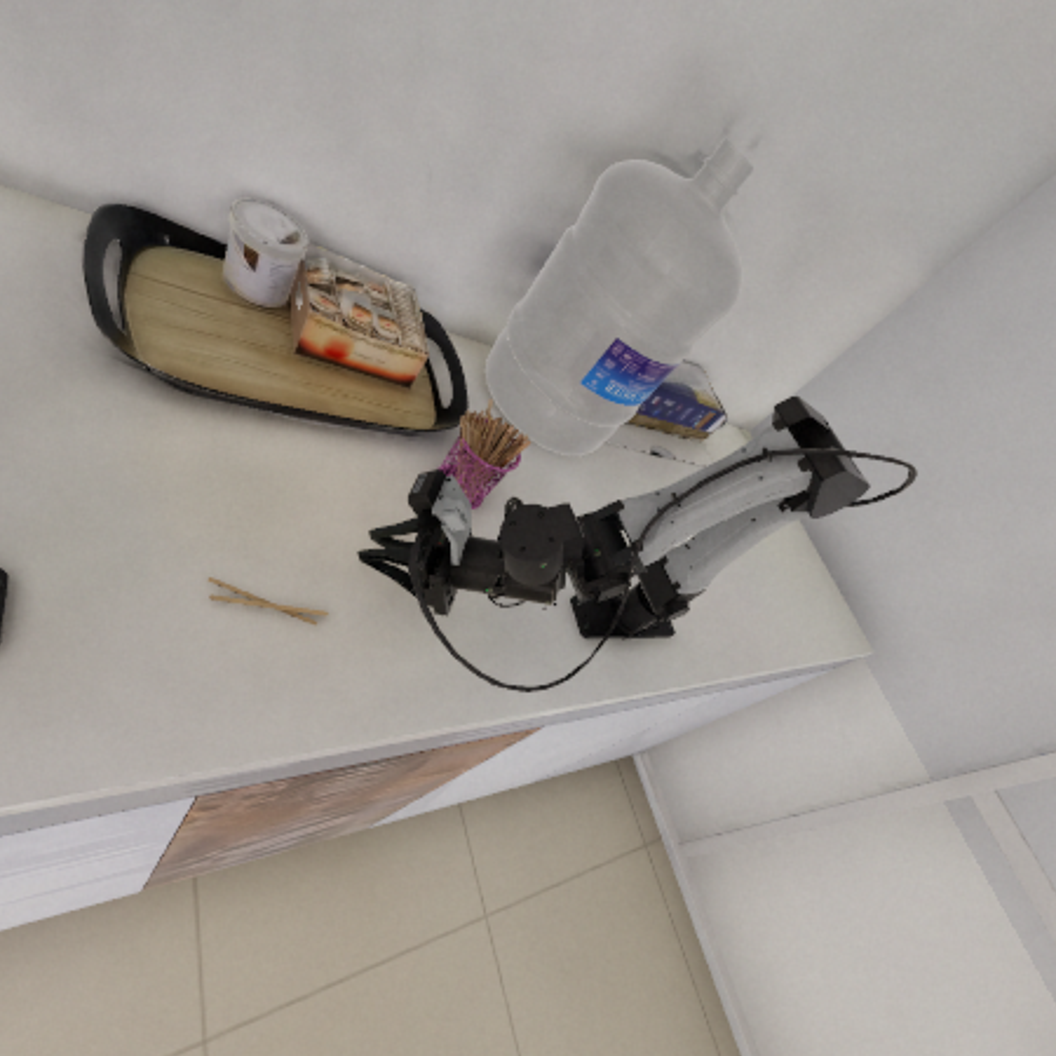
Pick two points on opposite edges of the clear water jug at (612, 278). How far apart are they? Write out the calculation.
Real span ≈ 24.9 cm
Endpoints: (558, 243), (701, 337)
Span in pixels = √((701 − 558)² + (337 − 243)²) = 171 px
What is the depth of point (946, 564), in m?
1.257
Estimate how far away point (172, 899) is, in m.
1.076
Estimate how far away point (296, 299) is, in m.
0.771
